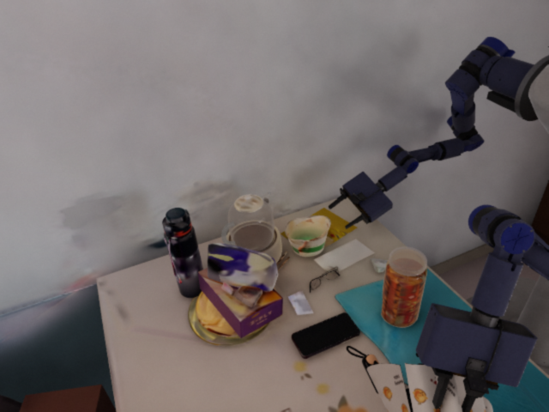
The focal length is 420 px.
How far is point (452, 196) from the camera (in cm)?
194.6
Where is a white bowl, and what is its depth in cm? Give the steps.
Position in the image: (315, 229)
Edge pixels: (286, 236), (326, 236)
Span in pixels = 326 - 286 = 40 px
True span ≈ 13.4 cm
Depth = focal length × true span / span in pixels = 420 × 13.4 / 40 = 140.7 cm
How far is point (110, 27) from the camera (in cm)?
100.2
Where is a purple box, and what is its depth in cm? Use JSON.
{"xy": [243, 320], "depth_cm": 104.3}
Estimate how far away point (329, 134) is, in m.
1.450
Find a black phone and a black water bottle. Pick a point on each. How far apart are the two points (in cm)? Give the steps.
Black phone: pixel (333, 330), depth ≈ 110.3 cm
Black water bottle: pixel (175, 224), depth ≈ 109.1 cm
Gap in the image plane ≈ 49.7 cm
Depth gap = 110.3 - 109.1 = 1.2 cm
Distance = √(gap in the image plane² + depth gap²) = √(49.7² + 1.2²) = 49.7 cm
